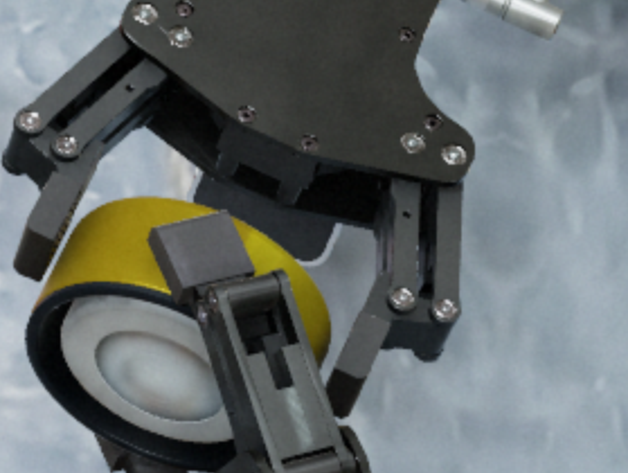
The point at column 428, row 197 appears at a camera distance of 1122 mm.
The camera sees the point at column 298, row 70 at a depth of 1118 mm.
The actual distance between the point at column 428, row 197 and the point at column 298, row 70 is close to 43 mm.
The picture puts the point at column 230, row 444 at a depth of 1103 mm.
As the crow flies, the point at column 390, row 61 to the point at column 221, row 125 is 44 mm.
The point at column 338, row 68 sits 1121 mm from the camera.
